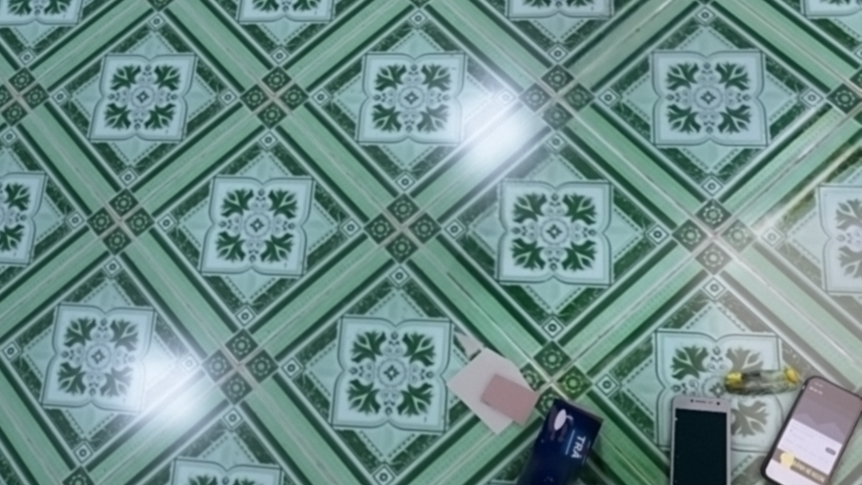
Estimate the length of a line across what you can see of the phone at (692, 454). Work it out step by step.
Real size ≈ 7.5 cm
Edges: (669, 454), (730, 454)
Size in the image = 730 − 669 = 61 px
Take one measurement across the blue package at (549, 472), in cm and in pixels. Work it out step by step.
Real size ≈ 6.9 cm
Edges: (525, 462), (575, 484)
Size in the image = √((575 − 525)² + (484 − 462)²) = 55 px
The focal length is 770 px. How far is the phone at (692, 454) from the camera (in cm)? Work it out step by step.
Distance = focal length × real size / size in the image = 770 × 7.5 / 61 = 94.7 cm
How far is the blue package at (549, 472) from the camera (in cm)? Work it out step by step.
Distance = focal length × real size / size in the image = 770 × 6.9 / 55 = 96.6 cm
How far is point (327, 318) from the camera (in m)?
1.125
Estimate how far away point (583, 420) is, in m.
1.017
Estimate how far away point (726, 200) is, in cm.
109.3
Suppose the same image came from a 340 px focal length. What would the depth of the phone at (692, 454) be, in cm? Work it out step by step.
Distance = focal length × real size / size in the image = 340 × 7.5 / 61 = 41.8 cm
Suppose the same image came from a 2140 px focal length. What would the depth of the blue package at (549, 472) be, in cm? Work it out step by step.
Distance = focal length × real size / size in the image = 2140 × 6.9 / 55 = 268.5 cm
